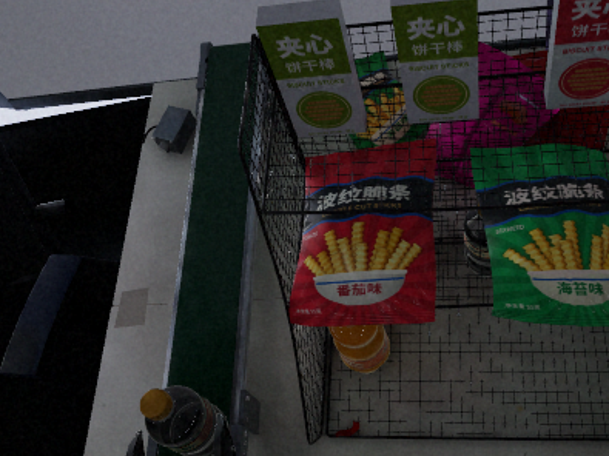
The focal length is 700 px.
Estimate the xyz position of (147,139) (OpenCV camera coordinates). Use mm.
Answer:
(-251, -143, 1136)

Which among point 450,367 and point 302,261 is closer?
point 302,261

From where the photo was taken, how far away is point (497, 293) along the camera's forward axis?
644mm

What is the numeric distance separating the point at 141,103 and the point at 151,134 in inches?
19.31

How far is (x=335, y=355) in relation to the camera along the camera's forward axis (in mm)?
900

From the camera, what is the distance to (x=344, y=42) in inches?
20.99

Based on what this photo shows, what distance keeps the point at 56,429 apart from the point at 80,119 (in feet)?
2.35

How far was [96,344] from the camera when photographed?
1354mm

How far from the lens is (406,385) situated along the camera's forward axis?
2.823ft

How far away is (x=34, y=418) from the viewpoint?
4.305 ft

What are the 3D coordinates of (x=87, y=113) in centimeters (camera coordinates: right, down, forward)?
(-49.1, -26.1, 161.2)

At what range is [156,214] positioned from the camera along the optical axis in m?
1.06

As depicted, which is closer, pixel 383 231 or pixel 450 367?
pixel 383 231

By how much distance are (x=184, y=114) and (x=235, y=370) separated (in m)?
0.44

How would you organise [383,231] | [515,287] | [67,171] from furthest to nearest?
[67,171]
[383,231]
[515,287]

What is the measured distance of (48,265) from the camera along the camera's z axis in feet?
3.80

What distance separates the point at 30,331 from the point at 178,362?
0.36 m
